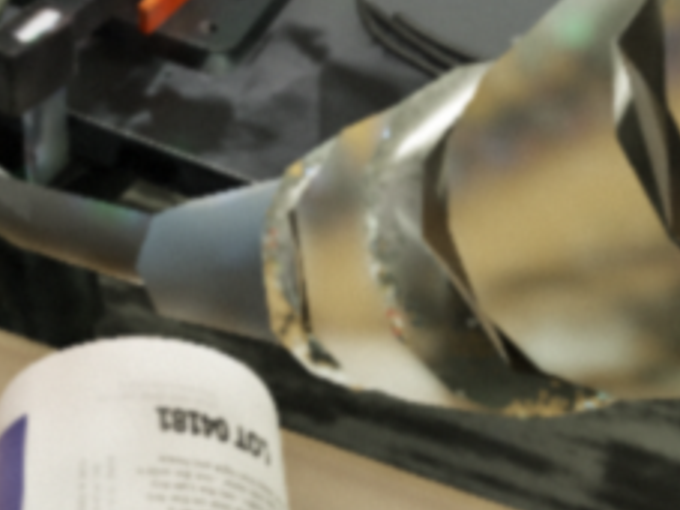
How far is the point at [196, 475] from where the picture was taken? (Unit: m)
0.168 meters
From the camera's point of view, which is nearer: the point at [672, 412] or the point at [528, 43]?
the point at [528, 43]
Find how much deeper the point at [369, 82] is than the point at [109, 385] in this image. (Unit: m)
0.289 meters
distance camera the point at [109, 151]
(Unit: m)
0.440 meters
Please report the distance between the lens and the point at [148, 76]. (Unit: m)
0.450 meters
